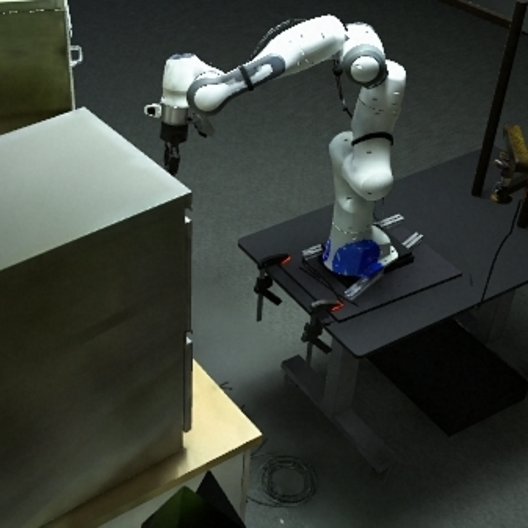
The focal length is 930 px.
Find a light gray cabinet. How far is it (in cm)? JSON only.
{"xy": [55, 353], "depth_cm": 167.7}
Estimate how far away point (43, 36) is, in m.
2.19
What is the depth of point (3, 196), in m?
1.67
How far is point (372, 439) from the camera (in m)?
3.10
